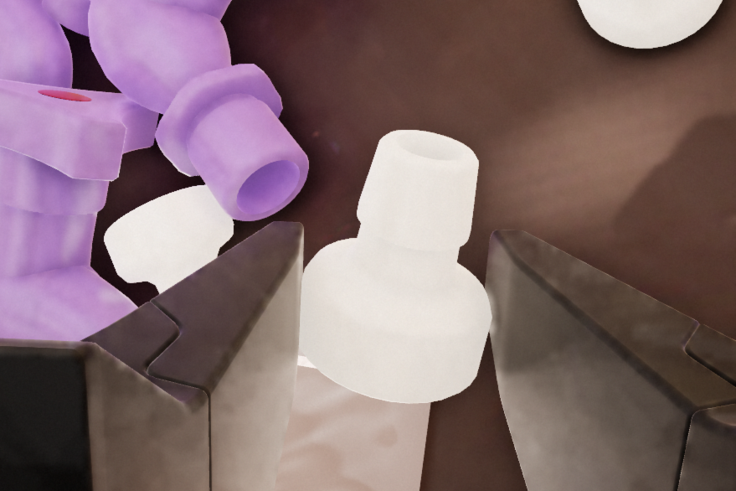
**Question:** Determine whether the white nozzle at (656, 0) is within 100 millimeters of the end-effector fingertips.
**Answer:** Yes.

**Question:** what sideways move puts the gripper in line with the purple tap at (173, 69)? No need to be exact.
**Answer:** 4 centimeters to the left.

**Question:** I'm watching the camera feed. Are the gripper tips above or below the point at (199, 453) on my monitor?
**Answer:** Above.

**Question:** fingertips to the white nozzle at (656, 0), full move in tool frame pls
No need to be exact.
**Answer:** 5 centimeters to the right / 3 centimeters up / 4 centimeters forward.

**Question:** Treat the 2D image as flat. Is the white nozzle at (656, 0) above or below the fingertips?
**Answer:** Above.

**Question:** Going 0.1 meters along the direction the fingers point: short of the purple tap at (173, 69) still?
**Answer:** No.

